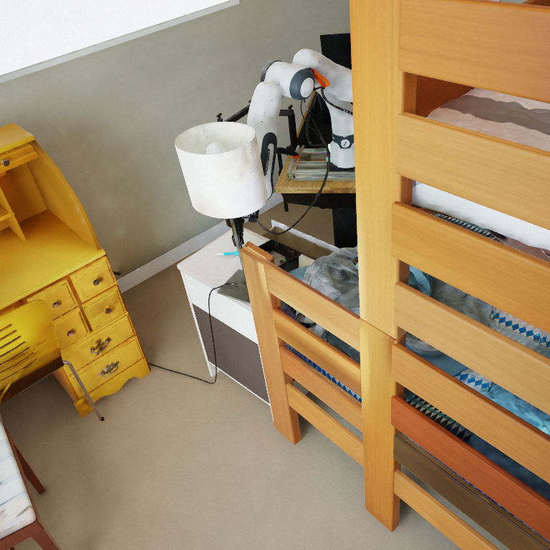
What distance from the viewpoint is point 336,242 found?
2611 millimetres

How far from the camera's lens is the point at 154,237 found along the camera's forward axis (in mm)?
3313

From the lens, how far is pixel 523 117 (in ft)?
3.575

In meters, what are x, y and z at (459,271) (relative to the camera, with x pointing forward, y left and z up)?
(1.098, -0.365, 0.006)

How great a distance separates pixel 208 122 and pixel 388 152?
2.301 m

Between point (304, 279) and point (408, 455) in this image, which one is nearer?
point (408, 455)

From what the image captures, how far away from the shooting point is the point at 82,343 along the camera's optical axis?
2419 mm

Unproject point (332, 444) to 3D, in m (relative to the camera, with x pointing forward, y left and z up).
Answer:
(2.337, -0.243, -0.713)

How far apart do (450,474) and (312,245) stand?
1.181 m

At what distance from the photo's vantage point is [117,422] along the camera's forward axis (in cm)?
256.2

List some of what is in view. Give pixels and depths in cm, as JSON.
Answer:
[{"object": "table lamp", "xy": [210, 149], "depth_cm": 174.5}]

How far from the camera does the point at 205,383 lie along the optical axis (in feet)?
8.804

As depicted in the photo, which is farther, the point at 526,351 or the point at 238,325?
the point at 238,325

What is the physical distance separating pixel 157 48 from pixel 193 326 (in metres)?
1.454

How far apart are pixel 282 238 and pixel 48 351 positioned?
1.112 metres

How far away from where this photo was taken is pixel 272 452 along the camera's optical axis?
234.0 cm

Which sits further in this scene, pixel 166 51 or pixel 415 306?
pixel 166 51

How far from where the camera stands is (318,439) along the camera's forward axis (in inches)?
93.09
